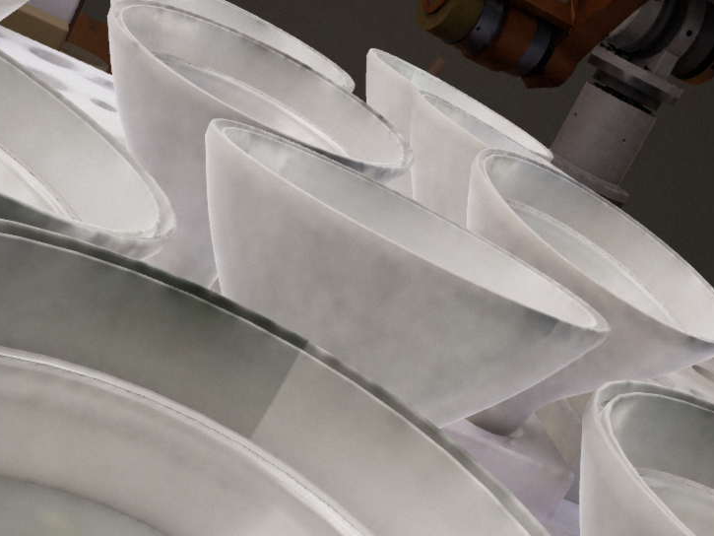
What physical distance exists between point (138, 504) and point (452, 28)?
3.059 feet

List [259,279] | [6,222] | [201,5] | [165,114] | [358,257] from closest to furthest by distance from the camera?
[6,222], [358,257], [259,279], [165,114], [201,5]

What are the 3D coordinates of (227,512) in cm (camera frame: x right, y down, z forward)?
(-2.0, 3.8, 20.4)

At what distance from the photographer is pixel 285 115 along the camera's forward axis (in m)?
0.515

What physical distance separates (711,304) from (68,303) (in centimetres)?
36.4

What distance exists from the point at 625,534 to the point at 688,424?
3.00 inches

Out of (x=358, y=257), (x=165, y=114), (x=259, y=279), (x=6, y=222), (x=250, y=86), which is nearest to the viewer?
(x=6, y=222)

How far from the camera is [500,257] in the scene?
397 mm

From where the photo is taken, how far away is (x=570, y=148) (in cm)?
166.0

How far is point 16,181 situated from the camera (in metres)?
0.303

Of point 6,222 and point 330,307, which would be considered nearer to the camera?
point 6,222

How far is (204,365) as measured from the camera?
209 mm

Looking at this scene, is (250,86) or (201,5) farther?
(201,5)

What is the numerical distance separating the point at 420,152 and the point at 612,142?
1.084 m

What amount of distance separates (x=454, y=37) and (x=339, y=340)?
83.0cm

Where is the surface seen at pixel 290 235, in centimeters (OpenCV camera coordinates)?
(-1.6, -0.7, 30.4)

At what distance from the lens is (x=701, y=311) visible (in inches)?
20.41

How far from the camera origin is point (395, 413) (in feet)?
0.669

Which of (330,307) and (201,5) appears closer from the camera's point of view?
(330,307)

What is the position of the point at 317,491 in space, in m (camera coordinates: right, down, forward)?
(-0.006, 0.034, 0.202)

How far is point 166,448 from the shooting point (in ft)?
0.673

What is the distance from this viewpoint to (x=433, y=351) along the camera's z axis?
0.308 meters

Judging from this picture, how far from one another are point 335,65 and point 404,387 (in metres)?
0.327
